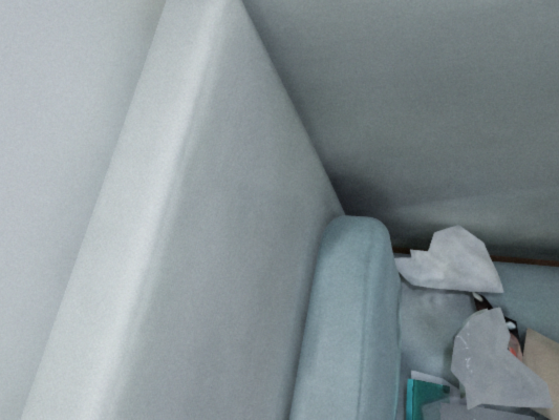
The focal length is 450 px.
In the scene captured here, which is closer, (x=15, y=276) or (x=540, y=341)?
(x=15, y=276)

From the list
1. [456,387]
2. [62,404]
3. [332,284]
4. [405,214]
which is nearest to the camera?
[62,404]

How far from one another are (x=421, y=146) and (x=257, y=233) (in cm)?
25.8

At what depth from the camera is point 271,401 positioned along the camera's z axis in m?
0.537

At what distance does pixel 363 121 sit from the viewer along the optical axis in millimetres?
547

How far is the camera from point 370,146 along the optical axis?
0.602 metres

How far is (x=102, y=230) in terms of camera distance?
12.05 inches

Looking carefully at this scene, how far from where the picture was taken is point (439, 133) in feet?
1.777

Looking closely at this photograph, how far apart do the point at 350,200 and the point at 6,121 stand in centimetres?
59.5

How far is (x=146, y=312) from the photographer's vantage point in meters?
0.296

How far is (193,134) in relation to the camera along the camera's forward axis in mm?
335

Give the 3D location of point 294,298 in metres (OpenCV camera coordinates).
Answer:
(0.020, 0.118, 0.593)

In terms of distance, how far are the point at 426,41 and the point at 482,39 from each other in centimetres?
4.7

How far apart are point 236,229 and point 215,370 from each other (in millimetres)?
127

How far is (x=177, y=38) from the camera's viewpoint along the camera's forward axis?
355mm

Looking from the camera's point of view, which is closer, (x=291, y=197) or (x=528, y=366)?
(x=291, y=197)

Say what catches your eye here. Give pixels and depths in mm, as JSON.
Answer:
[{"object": "translucent bag", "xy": [476, 348], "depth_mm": 634}, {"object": "crumpled white sheet", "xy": [455, 245], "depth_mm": 795}]

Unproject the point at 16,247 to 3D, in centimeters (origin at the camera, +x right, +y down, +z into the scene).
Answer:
(-17.4, 2.5, 29.1)
